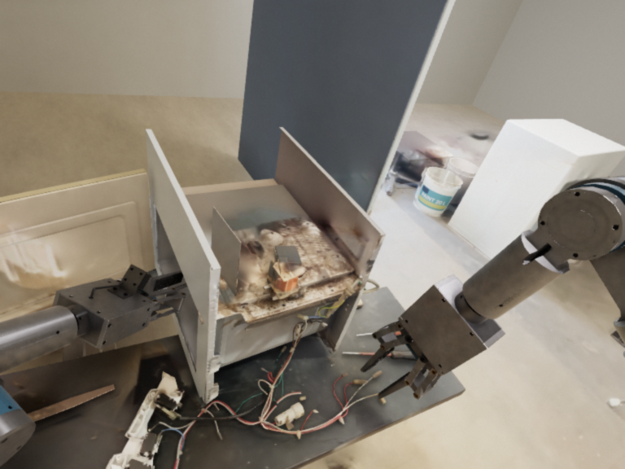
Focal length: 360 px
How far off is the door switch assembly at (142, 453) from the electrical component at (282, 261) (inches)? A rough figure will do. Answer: 13
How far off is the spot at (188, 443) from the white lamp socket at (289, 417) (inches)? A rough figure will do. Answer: 6
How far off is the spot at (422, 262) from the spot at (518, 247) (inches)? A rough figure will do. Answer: 83
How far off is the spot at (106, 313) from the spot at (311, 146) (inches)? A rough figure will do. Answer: 65
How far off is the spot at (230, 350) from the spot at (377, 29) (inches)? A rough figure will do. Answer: 53
